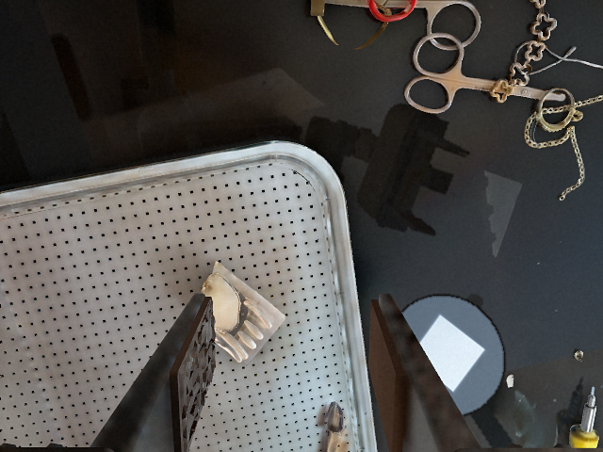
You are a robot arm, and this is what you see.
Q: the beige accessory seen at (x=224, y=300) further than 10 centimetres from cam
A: yes
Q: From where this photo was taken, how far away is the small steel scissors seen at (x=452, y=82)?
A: around 27.6 centimetres
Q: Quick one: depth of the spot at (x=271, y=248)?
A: around 29.0 centimetres
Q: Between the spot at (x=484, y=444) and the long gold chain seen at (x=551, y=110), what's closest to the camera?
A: the long gold chain seen at (x=551, y=110)
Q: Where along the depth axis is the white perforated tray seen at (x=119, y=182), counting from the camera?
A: around 26.1 centimetres
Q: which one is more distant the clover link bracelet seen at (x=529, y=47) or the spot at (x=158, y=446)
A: the clover link bracelet seen at (x=529, y=47)
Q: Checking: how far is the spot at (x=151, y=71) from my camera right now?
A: around 25.3 centimetres
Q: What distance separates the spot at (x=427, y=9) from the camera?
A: around 26.2 centimetres
